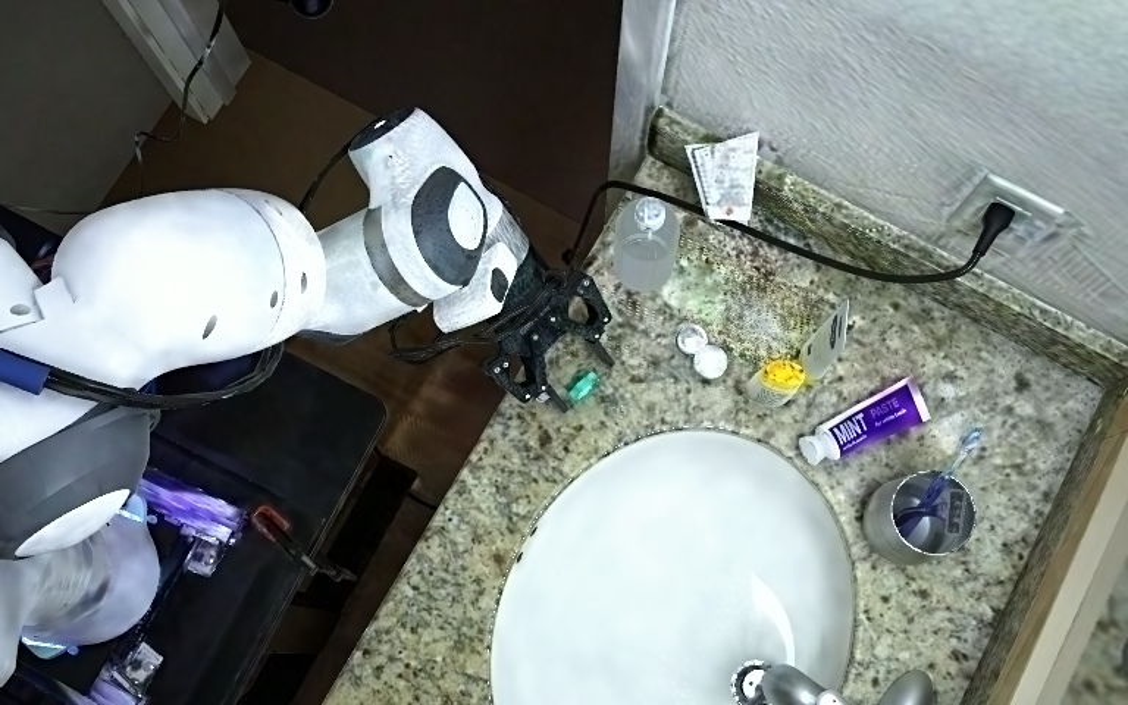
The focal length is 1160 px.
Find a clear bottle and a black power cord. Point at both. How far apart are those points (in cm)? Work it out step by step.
Clear bottle: pixel (638, 263), depth ≈ 115.7 cm
Black power cord: pixel (1000, 221), depth ≈ 101.5 cm
Offset across the image ≈ 30.9 cm
Depth offset = 115.7 − 101.5 = 14.2 cm
Distance = √(offset across the image² + depth offset²) = √(30.9² + 14.2²) = 34.0 cm
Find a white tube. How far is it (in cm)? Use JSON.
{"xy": [829, 350], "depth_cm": 111.3}
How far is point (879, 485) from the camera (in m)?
1.20
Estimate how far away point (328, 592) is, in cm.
199.1
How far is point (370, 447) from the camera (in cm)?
132.9
